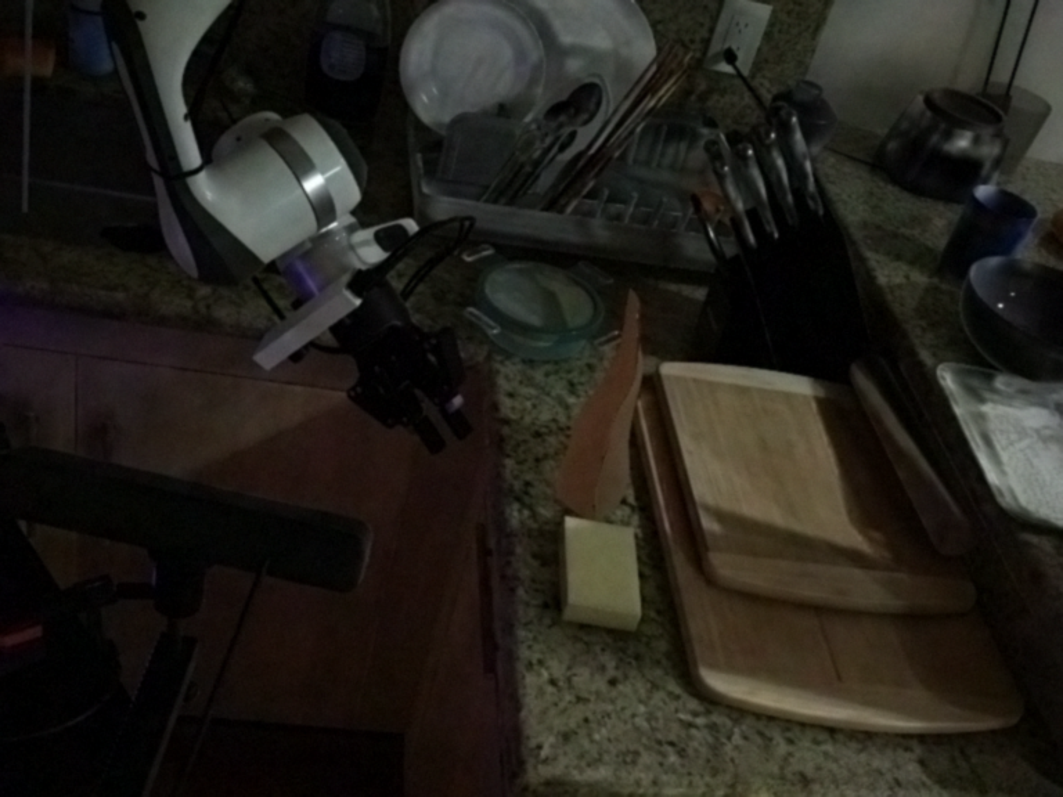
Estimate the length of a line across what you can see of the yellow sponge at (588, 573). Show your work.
Real size ≈ 7.2 cm
Edge pixels: (559, 575), (637, 572)
Size in the image = sqrt((637 - 559)^2 + (575 - 572)^2) = 78 px
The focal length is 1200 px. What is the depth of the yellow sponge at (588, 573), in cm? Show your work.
Distance = focal length * real size / size in the image = 1200 * 7.2 / 78 = 110.8 cm
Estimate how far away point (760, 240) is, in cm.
137.4
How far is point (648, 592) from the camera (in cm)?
112.3
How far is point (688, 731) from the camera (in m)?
1.00
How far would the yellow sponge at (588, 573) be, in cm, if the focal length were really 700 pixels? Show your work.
Distance = focal length * real size / size in the image = 700 * 7.2 / 78 = 64.6 cm
